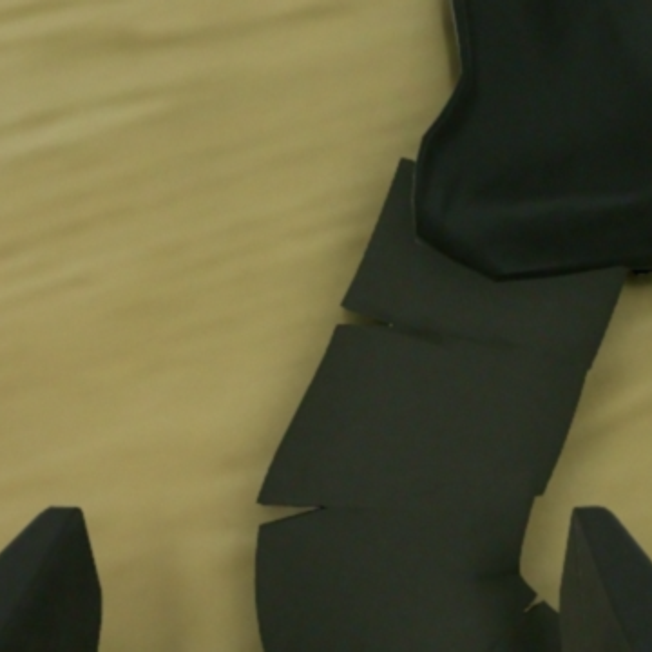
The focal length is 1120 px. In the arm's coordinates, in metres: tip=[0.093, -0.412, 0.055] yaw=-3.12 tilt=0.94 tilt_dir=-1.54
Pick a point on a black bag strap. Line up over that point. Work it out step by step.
Black bag strap: pixel (410, 491)
Where the gripper would land: (353, 583)
Offset right in the picture ≈ 0.007 m
Offset up in the picture ≈ 0.013 m
Picture right, in the arm's axes = (cos(yaw), sin(yaw)) = (cos(-3.12), sin(-3.12)) = (-1.000, -0.022)
Picture up, in the arm's axes = (-sin(yaw), cos(yaw)) = (0.022, -1.000)
Move = offset right × picture right + offset up × picture up = 0.007 × (-1.000, -0.022) + 0.013 × (0.022, -1.000) = (-0.007, -0.013) m
Target = tip + move = (0.093, -0.412) + (-0.007, -0.013) = (0.086, -0.425) m
Distance to move = √((-0.007)² + (-0.013)²) = 0.015 m
Already lined up (within 0.02 m)? 0.015 < 0.02, so yes
